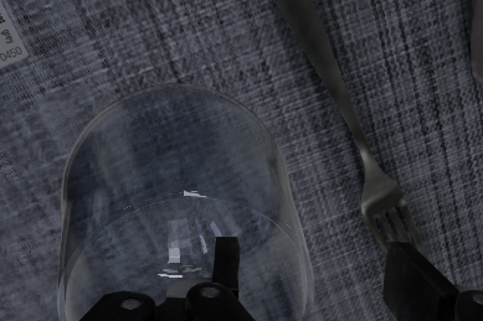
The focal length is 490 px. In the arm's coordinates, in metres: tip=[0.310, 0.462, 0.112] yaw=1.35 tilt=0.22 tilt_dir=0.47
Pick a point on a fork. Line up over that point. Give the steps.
Fork: at (301, 11)
Going straight down, the gripper lands at: (288, 223)
Error right in the image ≈ 0.013 m
Error up in the image ≈ 0.076 m
Image right, in the arm's axes = (cos(yaw), sin(yaw)) = (cos(1.35), sin(1.35)) = (0.219, 0.976)
Image up, in the arm's axes = (-sin(yaw), cos(yaw)) = (-0.976, 0.219)
Move = error right × image right + error up × image up = 0.013 × (0.219, 0.976) + 0.076 × (-0.976, 0.219) = (-0.071, 0.029) m
Goal = tip + move = (0.310, 0.462) + (-0.071, 0.029) = (0.239, 0.491) m
Distance to move = √((-0.071)² + 0.029²) = 0.077 m
Lined up already (within 0.02 m)? 0.077 ≥ 0.02, so no
